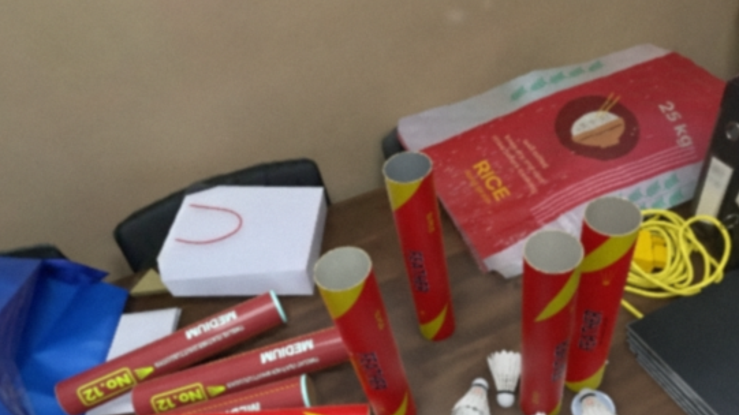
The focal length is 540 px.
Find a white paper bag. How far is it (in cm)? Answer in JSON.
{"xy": [221, 251], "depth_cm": 95.0}
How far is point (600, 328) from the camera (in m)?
0.662
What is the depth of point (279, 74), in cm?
118.8
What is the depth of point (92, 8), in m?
0.972
